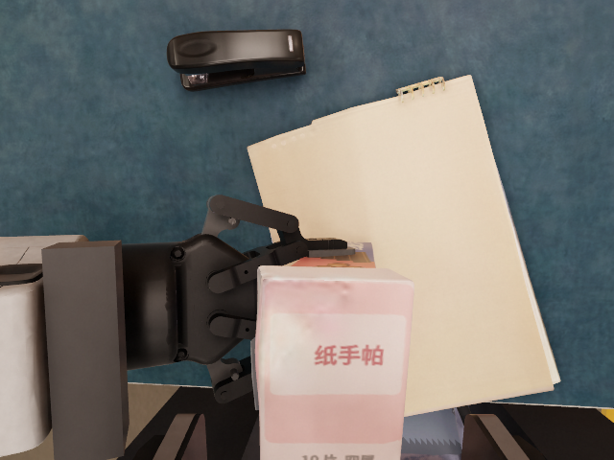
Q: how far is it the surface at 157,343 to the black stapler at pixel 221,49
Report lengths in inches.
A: About 9.3 inches
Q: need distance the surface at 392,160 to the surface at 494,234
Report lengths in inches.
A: About 4.5 inches
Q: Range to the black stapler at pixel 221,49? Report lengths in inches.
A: About 12.0 inches
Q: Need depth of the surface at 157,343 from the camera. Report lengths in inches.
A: About 7.9 inches
